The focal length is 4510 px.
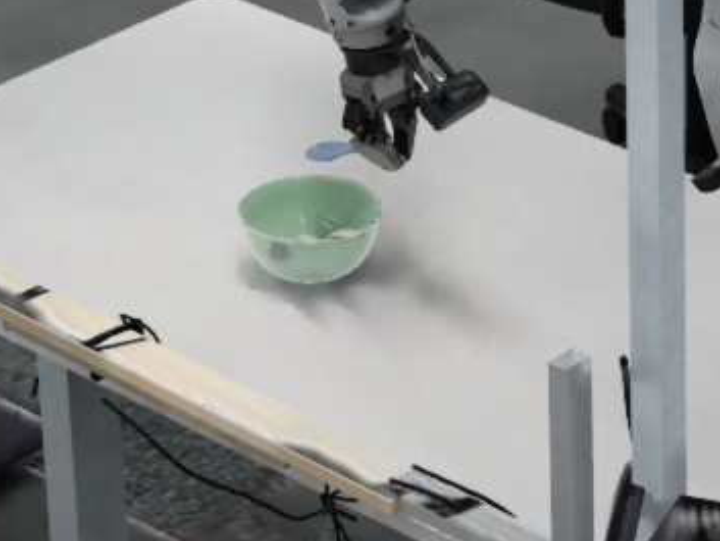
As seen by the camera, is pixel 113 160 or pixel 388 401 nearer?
pixel 388 401

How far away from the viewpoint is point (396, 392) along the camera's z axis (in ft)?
14.802

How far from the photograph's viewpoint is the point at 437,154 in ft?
16.337

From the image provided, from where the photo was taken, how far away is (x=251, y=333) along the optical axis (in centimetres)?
462.9

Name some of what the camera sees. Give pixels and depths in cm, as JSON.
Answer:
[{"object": "green bowl", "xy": [260, 215], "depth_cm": 476.2}]

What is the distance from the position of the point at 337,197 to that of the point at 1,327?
386mm

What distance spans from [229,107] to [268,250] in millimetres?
459

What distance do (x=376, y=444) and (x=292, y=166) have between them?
61.7cm

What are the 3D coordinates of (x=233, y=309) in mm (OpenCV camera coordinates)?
(-131, 40, 4677)

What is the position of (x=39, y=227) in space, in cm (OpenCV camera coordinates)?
(-34.4, -4.6, 485.4)

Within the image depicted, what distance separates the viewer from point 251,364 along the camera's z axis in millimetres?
4573

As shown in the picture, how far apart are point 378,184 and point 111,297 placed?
0.369 metres

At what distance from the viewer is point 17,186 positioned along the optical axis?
4941 millimetres

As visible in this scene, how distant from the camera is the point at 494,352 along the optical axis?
180.29 inches

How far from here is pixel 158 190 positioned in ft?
16.147

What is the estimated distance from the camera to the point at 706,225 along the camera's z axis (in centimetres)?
481.0

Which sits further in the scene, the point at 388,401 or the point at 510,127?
the point at 510,127
